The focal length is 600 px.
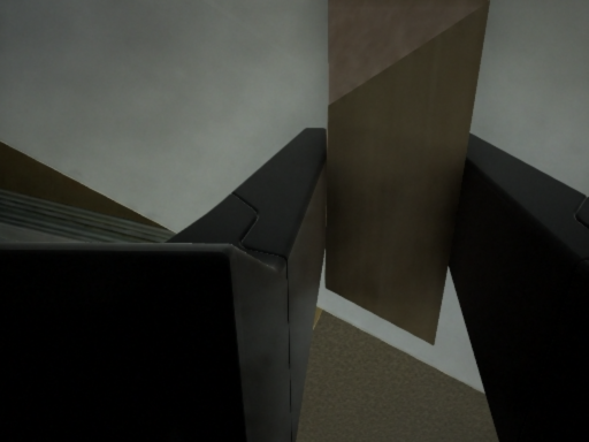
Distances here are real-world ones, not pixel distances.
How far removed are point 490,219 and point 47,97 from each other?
10.9cm

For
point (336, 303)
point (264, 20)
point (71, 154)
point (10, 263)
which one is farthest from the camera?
point (336, 303)

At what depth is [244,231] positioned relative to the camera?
0.224ft

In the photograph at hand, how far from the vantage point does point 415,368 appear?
174.6 centimetres

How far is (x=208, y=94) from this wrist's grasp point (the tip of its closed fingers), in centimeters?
4.9

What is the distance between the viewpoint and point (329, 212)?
0.096m

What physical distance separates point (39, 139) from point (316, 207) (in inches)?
3.72

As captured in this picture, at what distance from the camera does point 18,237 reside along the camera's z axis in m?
0.405

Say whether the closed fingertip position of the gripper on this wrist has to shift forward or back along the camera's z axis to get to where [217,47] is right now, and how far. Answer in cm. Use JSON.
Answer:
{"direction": "forward", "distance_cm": 2.3}

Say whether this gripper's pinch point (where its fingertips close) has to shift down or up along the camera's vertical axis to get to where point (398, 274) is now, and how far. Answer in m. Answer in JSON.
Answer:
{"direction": "down", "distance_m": 0.021}

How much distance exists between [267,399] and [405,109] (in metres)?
0.047

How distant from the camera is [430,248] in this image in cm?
10.0

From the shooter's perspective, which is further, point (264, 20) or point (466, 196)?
point (264, 20)

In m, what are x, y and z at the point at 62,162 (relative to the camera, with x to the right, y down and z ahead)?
(-0.059, -0.015, 0.154)

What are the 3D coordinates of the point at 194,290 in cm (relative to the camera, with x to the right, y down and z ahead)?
(-0.7, 0.5, 4.0)

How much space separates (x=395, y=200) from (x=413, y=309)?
0.024 meters

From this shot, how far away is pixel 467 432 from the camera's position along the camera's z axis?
6.247 feet

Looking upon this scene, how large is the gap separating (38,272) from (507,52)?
122mm

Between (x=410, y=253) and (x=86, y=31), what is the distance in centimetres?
8.8

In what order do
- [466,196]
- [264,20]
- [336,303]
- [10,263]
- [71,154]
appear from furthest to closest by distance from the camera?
[336,303], [71,154], [264,20], [466,196], [10,263]

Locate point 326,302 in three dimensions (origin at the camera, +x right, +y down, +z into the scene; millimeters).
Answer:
(9, 24, 179)

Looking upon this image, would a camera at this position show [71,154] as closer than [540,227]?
No

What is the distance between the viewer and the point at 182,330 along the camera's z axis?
0.139 ft

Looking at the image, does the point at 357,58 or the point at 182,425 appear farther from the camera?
the point at 357,58

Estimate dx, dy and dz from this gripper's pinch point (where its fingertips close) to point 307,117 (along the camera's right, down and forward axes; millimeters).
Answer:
(-11, -13, 33)

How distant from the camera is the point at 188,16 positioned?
0.432ft

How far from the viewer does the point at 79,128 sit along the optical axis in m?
0.148
